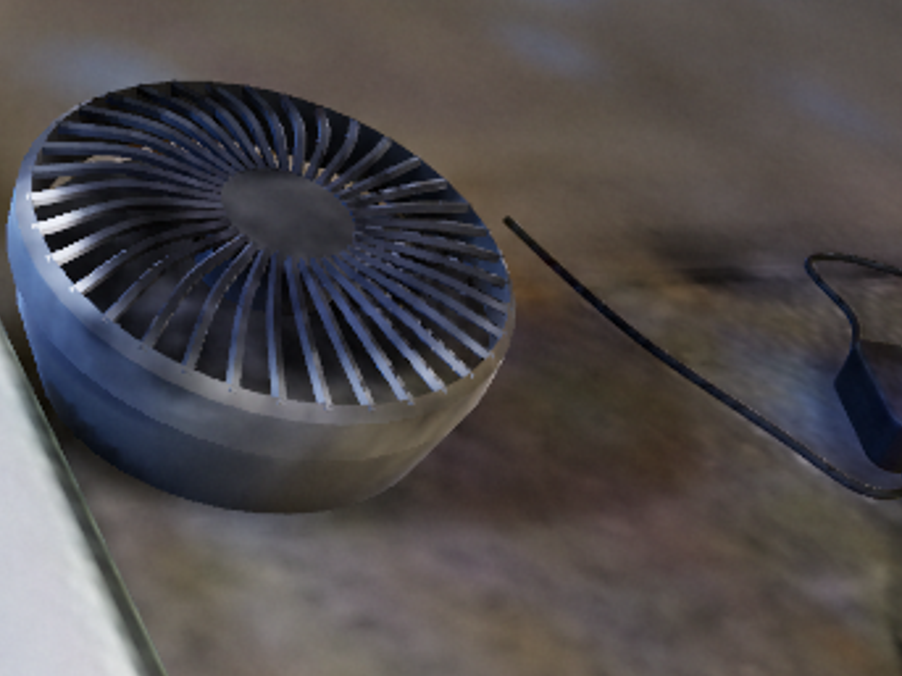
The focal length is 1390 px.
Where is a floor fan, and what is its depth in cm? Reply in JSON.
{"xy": [290, 380], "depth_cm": 52.5}
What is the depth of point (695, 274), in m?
0.827
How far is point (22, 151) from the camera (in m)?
0.709
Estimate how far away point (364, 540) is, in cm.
54.7
